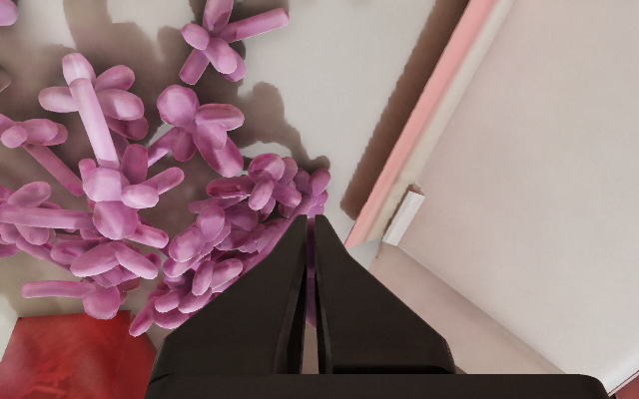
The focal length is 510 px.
**Question:** Which would the camera see as farther away: the surface at (116, 364) or the surface at (555, 77)?
**Answer:** the surface at (116, 364)

**Question:** the depth at the surface at (516, 372) (millimeters)?
**Answer:** roughly 246 mm

**Question:** From the camera, how far is the surface at (249, 274) (millimeters)?
**Answer:** roughly 108 mm

